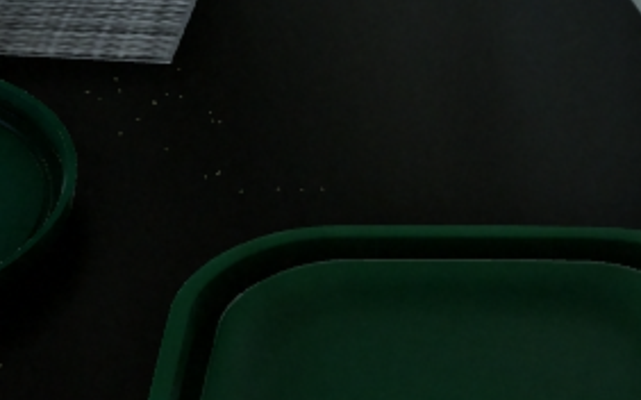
1. Which one is more distant from the lens: the surface at (408, 312) or the surface at (433, 1)?
A. the surface at (433, 1)
B. the surface at (408, 312)
A. the surface at (433, 1)
2. Which one is more distant from the lens: the surface at (307, 257) or the surface at (169, 30)?
A. the surface at (169, 30)
B. the surface at (307, 257)
A. the surface at (169, 30)
3. How far is the surface at (21, 85) from where the picture was taken?
A. 30.6 cm
B. 48.1 cm
B. 48.1 cm
4. Find the distance between the surface at (592, 157) and the surface at (169, 30).
A. 8.9 cm
B. 12.6 cm
A. 8.9 cm
5. What's the camera's distance to the surface at (473, 135)?
A. 87.3 cm
B. 24.2 cm
C. 46.0 cm
D. 166.0 cm
C. 46.0 cm
6. How far is the surface at (592, 157) from where the picture was taken?
A. 24.8 cm
B. 45.1 cm
B. 45.1 cm
